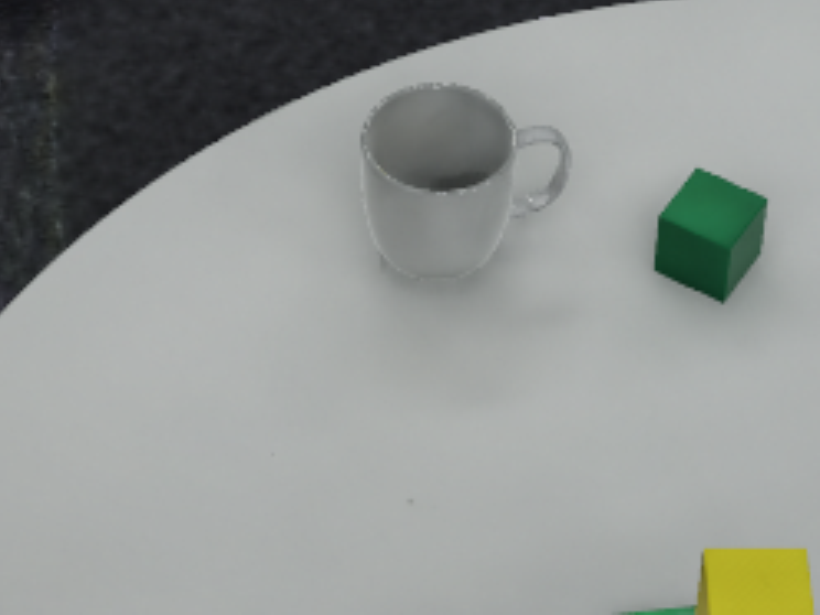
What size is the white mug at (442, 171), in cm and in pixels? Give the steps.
True size ≈ 10.8 cm
Opposite edges: (371, 234), (508, 115)
Size in pixels = √((508 − 371)² + (234 − 115)²) = 181 px
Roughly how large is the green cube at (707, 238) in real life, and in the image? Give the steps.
True size ≈ 6.9 cm
Opposite edges: (686, 287), (733, 182)
Size in pixels = √((733 − 686)² + (287 − 182)²) = 115 px
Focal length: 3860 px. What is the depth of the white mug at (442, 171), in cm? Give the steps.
Distance from the camera = focal length × true size / size in pixels = 3860 × 10.8 / 181 = 230.3 cm
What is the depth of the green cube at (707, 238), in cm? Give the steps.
Distance from the camera = focal length × true size / size in pixels = 3860 × 6.9 / 115 = 231.6 cm
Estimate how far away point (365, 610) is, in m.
2.147
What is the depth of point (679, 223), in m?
2.300
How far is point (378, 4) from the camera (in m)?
3.543
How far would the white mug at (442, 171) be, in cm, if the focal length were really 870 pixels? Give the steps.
Distance from the camera = focal length × true size / size in pixels = 870 × 10.8 / 181 = 51.9 cm
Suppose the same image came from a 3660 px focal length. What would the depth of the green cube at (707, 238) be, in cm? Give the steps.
Distance from the camera = focal length × true size / size in pixels = 3660 × 6.9 / 115 = 219.6 cm
